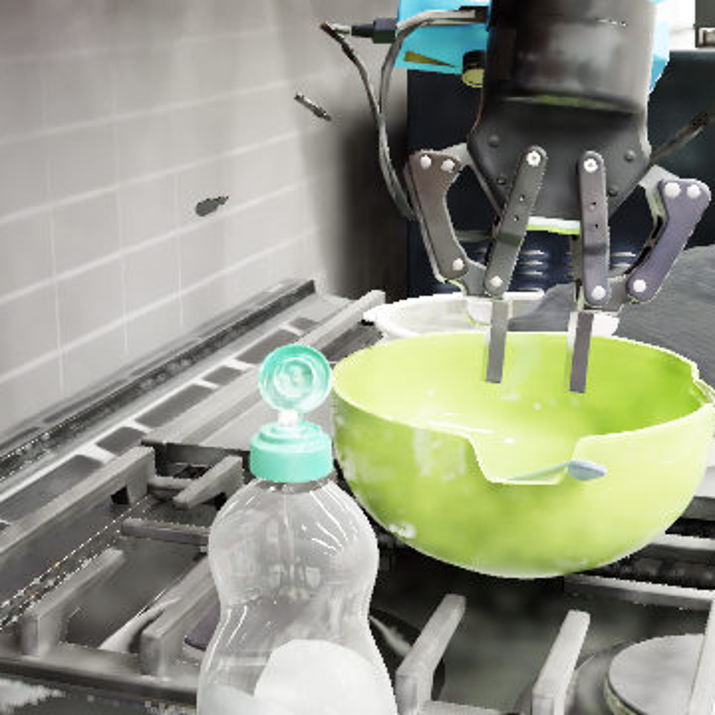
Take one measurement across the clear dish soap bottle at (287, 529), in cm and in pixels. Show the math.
Physical size ≈ 5.9 cm
Edge pixels: (210, 529), (372, 529)
Apparent size = 372 - 210 = 162 px
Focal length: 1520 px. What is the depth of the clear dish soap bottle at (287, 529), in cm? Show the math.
Depth = focal length · physical size / apparent size = 1520 · 5.9 / 162 = 55.4 cm
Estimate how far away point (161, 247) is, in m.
1.136
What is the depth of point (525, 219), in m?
0.669
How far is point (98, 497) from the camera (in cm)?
84.8
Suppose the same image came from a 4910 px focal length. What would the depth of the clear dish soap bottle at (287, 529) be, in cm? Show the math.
Depth = focal length · physical size / apparent size = 4910 · 5.9 / 162 = 178.8 cm
